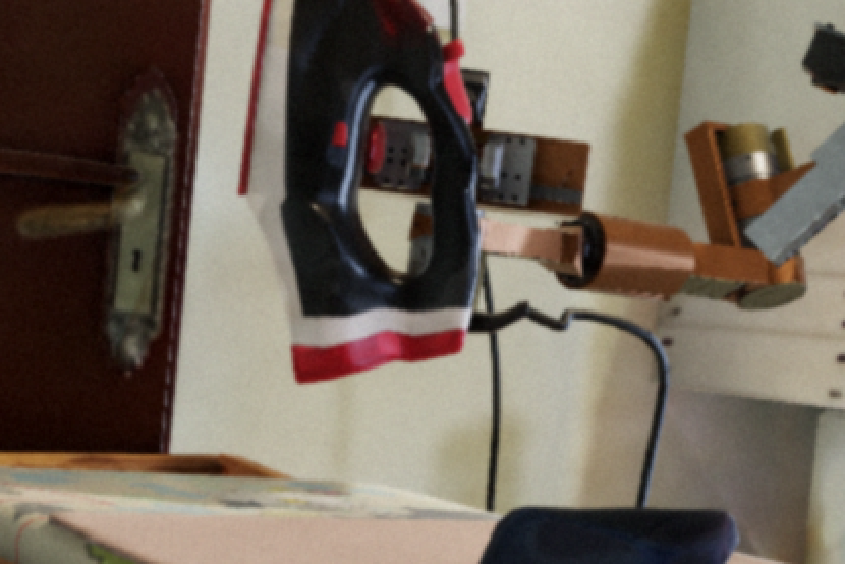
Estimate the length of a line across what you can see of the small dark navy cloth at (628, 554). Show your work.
True size ≈ 10.8 cm
Endpoints: (484, 550), (728, 558)
Size in the image = √((728 − 484)² + (558 − 550)²) = 244 px
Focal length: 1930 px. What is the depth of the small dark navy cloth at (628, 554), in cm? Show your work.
Depth = focal length × true size / size in the image = 1930 × 10.8 / 244 = 85.4 cm
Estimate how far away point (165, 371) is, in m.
1.452
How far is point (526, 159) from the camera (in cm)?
111.8
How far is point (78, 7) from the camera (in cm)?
140.4
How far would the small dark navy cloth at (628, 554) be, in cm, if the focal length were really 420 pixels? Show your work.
Depth = focal length × true size / size in the image = 420 × 10.8 / 244 = 18.6 cm
